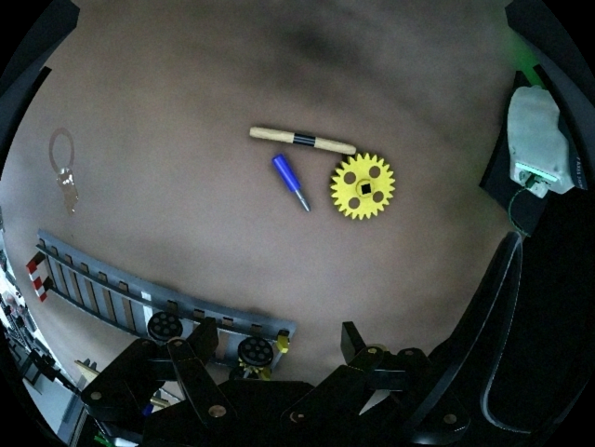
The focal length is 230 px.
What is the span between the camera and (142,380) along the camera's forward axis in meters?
0.081

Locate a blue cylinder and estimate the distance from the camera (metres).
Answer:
(288, 176), 0.227 metres

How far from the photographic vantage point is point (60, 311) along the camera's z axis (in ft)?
1.041

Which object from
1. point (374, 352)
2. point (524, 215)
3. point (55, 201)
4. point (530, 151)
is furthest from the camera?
point (524, 215)

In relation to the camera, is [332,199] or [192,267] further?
[192,267]

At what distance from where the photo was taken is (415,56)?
0.620ft

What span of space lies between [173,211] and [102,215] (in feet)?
0.409

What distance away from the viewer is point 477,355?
329mm

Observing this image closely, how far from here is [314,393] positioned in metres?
0.065

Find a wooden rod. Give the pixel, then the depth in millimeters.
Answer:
(271,134), 212 millimeters

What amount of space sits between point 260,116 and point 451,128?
23.3 centimetres

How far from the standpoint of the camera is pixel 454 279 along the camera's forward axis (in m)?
0.330

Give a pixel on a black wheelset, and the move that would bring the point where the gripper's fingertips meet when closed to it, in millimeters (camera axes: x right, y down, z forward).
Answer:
(163, 331), offset (-170, 70, 95)

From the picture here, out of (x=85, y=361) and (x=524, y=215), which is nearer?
(x=85, y=361)

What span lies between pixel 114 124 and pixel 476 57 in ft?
1.565

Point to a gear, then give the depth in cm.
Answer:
(376,185), 23.8 cm

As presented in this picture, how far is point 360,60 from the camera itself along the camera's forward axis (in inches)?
7.60

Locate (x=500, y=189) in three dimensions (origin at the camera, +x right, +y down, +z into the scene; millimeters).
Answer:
(315, -53, 252)

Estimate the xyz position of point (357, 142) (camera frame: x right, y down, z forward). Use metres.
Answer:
(0.065, -0.087, 0.231)

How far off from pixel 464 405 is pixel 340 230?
18.84 inches

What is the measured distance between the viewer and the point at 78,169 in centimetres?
20.7
